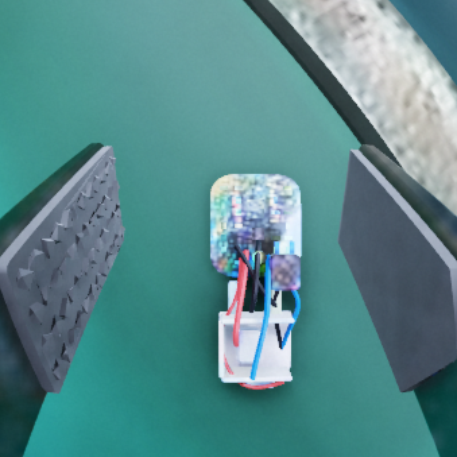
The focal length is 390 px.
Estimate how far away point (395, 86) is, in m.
0.155
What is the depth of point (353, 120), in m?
0.168
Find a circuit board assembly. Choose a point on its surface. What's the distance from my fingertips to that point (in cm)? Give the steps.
Where the fingertips would meet: at (231, 194), depth ≈ 9.1 cm
Circuit board assembly: at (266, 227), depth ≈ 15.8 cm
Forward = object depth − fingertip depth = 15.8 − 9.1 = 6.7 cm
Right of the fingertips ≈ 1.2 cm
Down from the fingertips ≈ 0.7 cm
Straight-line distance = √(forward² + right² + down²) = √(6.7² + 1.2² + 0.7²) = 6.8 cm
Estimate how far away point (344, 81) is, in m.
0.154
